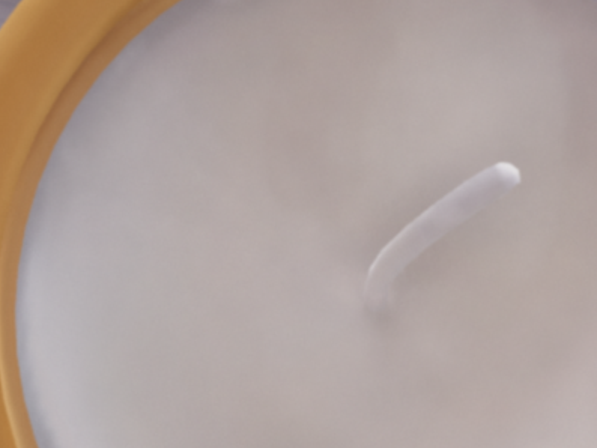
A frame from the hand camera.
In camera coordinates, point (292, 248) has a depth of 122 millimeters.
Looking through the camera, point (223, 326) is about 121 millimeters away.
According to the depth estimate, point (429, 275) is 122 millimeters from the camera.
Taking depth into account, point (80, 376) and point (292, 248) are 21 millimeters apart.
